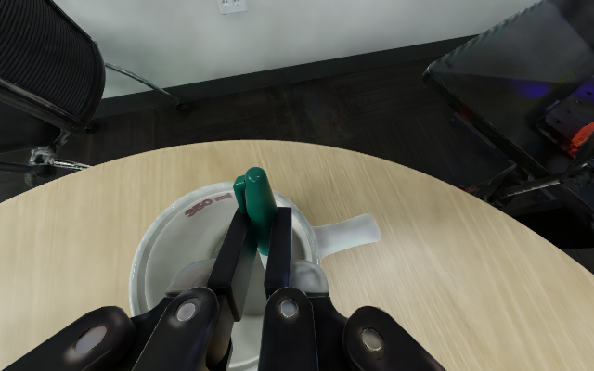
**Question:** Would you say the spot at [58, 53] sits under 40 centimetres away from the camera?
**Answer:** No

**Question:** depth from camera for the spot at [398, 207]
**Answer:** 21.3 centimetres

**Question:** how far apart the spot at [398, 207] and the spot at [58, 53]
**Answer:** 90.4 centimetres

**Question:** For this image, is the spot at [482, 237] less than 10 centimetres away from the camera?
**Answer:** No

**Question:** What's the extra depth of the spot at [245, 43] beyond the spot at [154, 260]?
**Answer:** 86.5 centimetres

